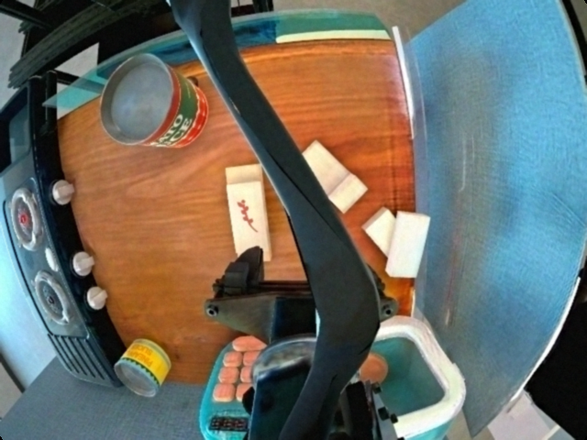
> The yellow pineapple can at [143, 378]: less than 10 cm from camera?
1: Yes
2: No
2: No
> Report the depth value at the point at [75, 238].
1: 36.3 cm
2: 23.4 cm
2: 23.4 cm
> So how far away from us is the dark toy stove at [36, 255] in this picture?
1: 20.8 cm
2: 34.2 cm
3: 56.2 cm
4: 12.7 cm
1: 20.8 cm
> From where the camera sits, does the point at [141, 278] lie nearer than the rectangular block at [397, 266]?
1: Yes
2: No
2: No
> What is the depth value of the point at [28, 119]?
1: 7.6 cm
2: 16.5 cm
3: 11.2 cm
2: 16.5 cm
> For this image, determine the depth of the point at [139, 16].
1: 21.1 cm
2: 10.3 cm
1: 21.1 cm
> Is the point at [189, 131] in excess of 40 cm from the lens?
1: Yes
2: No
2: No
